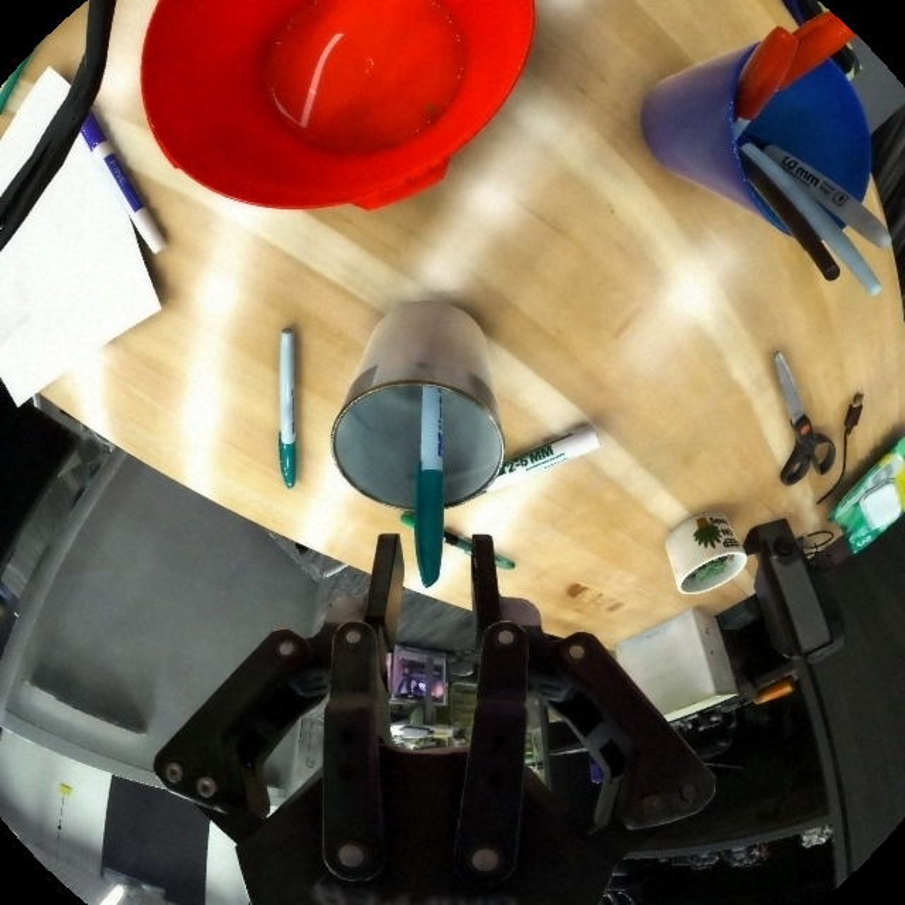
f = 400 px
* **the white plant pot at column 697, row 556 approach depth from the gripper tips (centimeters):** 11.9
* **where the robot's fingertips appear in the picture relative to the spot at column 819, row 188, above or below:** below
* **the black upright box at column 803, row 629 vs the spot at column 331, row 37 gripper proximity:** spot at column 331, row 37
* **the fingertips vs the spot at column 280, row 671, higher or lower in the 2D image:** higher
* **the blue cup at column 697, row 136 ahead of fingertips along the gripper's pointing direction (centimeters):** 4.7
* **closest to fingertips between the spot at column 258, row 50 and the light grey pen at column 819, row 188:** light grey pen at column 819, row 188
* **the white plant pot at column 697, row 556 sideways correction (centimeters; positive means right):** 24.1
